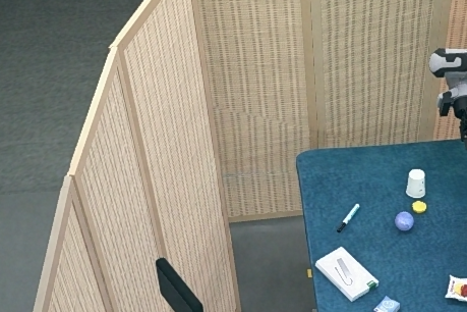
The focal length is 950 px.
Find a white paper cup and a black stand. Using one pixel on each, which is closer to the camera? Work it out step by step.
White paper cup: pixel (416, 188), depth ≈ 332.7 cm
Black stand: pixel (192, 305), depth ≈ 185.4 cm
Comparison: 185.4 < 332.7
Answer: black stand
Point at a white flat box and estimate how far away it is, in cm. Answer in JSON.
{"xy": [339, 274], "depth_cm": 310.2}
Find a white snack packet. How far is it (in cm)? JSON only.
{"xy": [460, 289], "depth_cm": 303.3}
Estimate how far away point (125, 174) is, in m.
2.589
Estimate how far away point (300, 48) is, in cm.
365.2
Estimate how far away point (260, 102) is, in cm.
383.7
